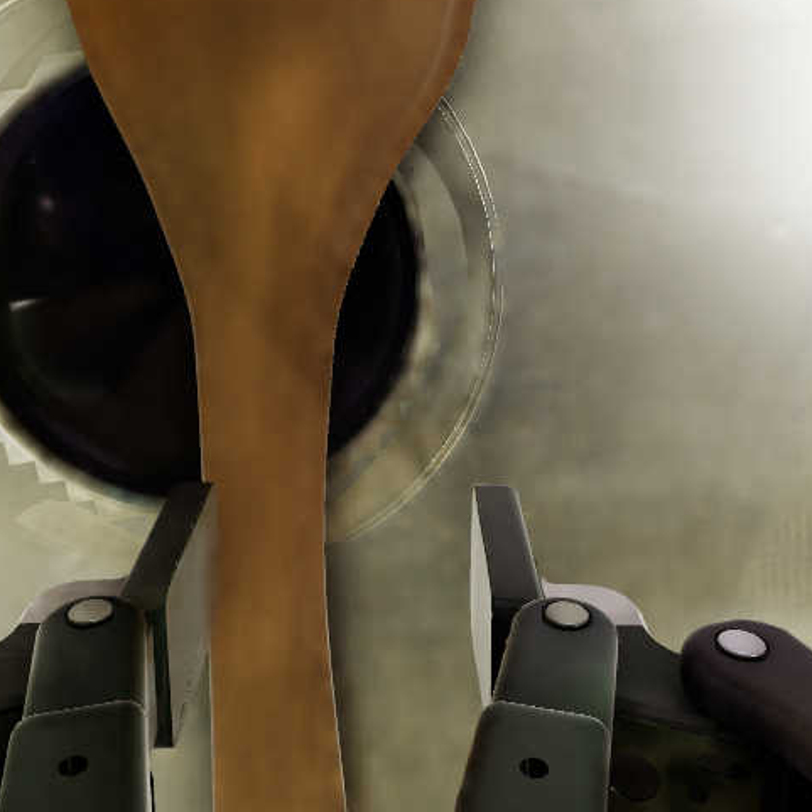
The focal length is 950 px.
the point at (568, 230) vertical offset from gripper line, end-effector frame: Up: 4.7 cm
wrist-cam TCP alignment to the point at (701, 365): Right: 6.6 cm and up: 2.1 cm
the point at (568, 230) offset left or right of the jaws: Right: 4.0 cm
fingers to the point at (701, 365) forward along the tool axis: 2.6 cm
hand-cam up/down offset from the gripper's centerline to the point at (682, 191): Up: 5.4 cm
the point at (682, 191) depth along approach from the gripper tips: 2.6 cm
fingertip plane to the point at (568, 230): 2.6 cm
